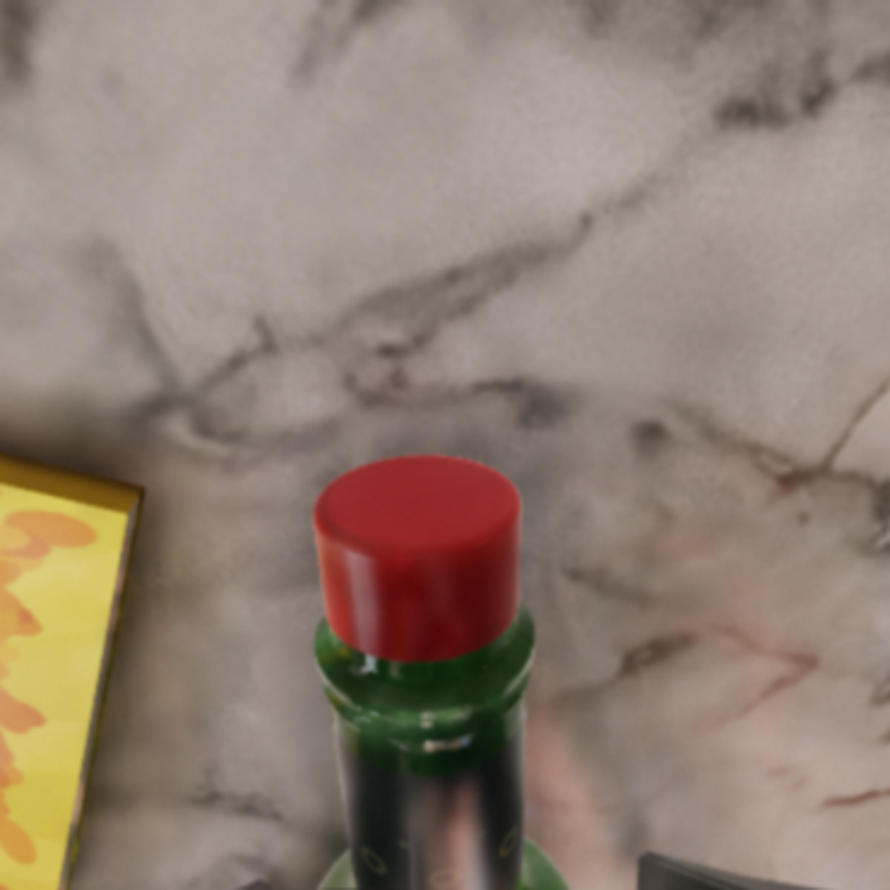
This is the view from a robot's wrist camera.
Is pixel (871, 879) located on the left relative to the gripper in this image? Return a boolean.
false
